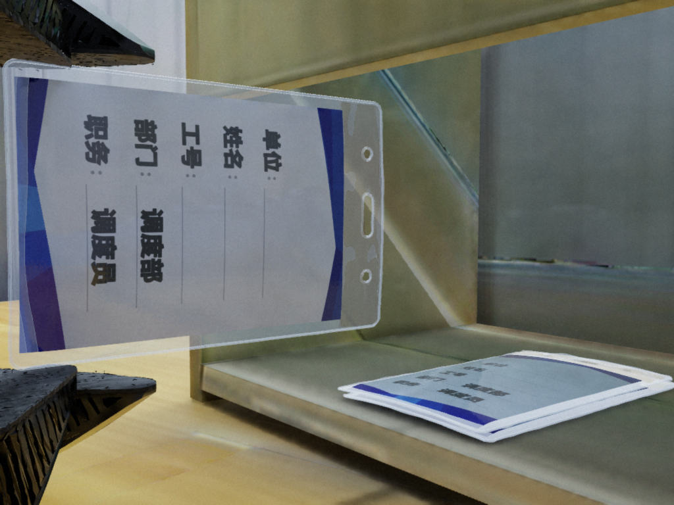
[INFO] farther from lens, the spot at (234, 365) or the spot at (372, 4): The spot at (234, 365)
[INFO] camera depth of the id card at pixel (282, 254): 8.8 inches
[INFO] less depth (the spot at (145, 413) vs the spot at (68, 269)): The spot at (68, 269)
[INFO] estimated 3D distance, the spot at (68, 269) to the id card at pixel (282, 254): 2.5 inches
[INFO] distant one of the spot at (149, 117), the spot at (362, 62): The spot at (362, 62)
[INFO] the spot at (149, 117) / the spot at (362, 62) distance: 3.5 inches
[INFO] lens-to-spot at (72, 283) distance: 7.3 inches
